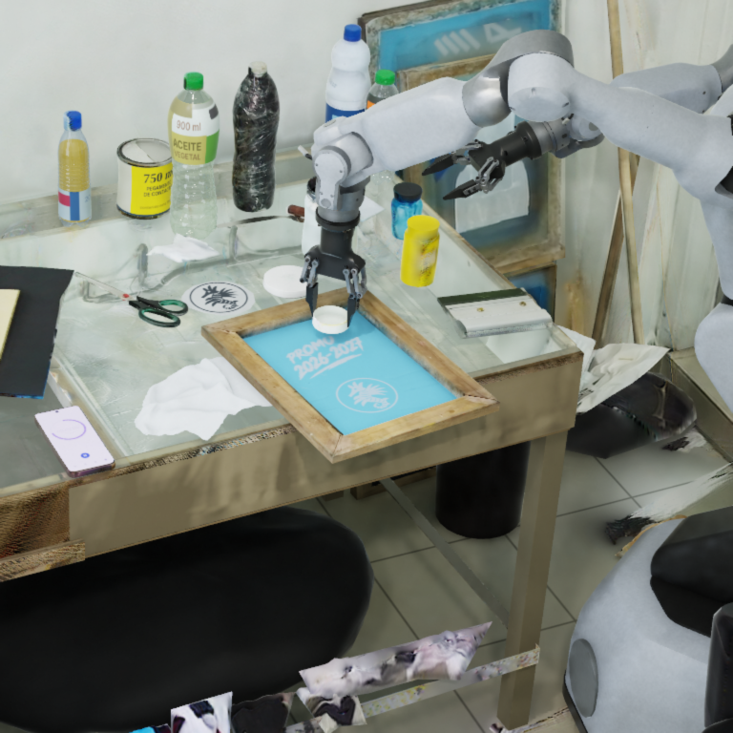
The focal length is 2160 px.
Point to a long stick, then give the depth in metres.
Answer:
(622,156), 4.296 metres

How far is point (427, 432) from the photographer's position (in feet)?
10.546

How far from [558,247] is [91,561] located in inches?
50.01

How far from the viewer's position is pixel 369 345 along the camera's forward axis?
3.409 m

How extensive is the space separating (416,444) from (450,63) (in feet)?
3.412

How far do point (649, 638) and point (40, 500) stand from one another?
114.4 centimetres

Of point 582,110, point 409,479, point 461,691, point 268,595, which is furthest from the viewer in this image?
point 409,479

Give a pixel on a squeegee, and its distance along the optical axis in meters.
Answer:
(519, 308), 3.509 meters

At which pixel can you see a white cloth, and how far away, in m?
(174, 399), 3.234 m

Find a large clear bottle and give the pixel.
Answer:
(186, 193)

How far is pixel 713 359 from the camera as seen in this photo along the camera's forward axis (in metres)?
3.493

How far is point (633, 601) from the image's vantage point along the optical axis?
12.250 ft

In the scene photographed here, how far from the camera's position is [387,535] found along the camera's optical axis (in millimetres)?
4318

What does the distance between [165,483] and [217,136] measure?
0.683 meters

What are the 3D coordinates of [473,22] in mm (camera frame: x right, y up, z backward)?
(206, 661, -4153)

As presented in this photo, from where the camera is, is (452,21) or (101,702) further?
(452,21)

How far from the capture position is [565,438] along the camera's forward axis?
3.538 meters

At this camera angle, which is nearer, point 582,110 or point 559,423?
point 582,110

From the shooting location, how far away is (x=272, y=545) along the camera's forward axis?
3753mm

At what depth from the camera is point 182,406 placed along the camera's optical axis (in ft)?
10.595

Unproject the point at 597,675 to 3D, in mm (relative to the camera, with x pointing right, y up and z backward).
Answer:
(399, -533, -3729)

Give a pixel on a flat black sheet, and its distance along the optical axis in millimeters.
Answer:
(40, 309), 3427 millimeters
